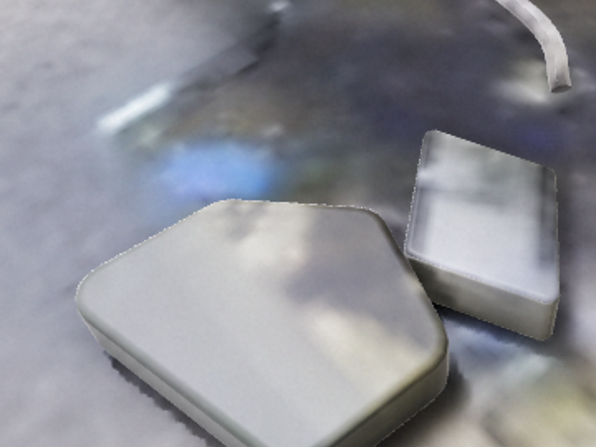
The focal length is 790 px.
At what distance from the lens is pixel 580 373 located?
0.250 meters

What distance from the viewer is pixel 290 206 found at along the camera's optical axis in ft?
0.906

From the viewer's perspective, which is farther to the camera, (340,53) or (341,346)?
(340,53)

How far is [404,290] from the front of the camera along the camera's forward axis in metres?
0.248

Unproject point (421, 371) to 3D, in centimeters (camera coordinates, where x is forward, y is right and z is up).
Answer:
(23.2, 3.6, -4.3)

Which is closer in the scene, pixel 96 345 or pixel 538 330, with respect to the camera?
pixel 538 330

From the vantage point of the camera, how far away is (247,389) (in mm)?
236

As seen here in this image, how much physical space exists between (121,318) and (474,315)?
4.52 inches

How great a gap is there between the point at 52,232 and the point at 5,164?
0.159 feet

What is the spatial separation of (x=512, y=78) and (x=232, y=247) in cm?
15.2

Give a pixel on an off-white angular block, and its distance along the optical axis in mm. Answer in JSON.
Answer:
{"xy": [272, 315], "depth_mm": 250}

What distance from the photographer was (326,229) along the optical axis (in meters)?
0.268

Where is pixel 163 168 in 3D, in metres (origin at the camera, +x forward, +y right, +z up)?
(0.332, -0.055, 0.023)

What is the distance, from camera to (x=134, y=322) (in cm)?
25.6

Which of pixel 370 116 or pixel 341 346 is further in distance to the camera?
pixel 370 116

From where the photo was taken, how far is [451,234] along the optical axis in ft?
0.849

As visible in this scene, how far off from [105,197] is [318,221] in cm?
10.2

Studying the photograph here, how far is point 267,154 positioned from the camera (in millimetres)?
329
